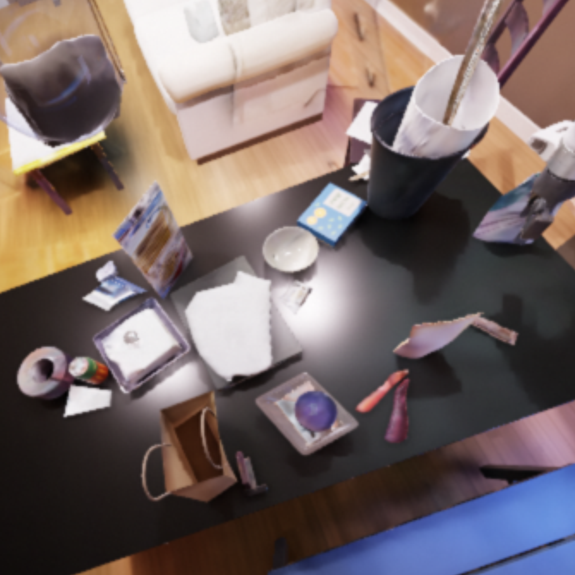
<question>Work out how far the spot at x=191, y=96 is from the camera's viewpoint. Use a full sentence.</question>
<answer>Seen from the camera, the spot at x=191, y=96 lies at a depth of 199 cm.</answer>
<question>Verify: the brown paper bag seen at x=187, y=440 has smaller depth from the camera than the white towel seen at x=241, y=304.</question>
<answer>yes</answer>
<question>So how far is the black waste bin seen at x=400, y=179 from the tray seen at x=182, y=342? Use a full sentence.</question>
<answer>A straight line from the black waste bin seen at x=400, y=179 to the tray seen at x=182, y=342 would be 76 cm long.</answer>
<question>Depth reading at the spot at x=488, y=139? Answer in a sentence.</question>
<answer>The camera's distance to the spot at x=488, y=139 comes out to 245 cm.</answer>
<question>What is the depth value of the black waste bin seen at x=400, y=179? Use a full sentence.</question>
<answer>The camera depth at the black waste bin seen at x=400, y=179 is 95 cm.</answer>
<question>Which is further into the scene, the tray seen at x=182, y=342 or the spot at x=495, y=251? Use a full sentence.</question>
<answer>Of the tray seen at x=182, y=342 and the spot at x=495, y=251, the one sitting further away is the spot at x=495, y=251.</answer>
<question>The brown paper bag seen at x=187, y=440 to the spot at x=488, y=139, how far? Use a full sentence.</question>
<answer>Measured in 3D, the distance from the brown paper bag seen at x=187, y=440 to the spot at x=488, y=139 is 266 cm.</answer>
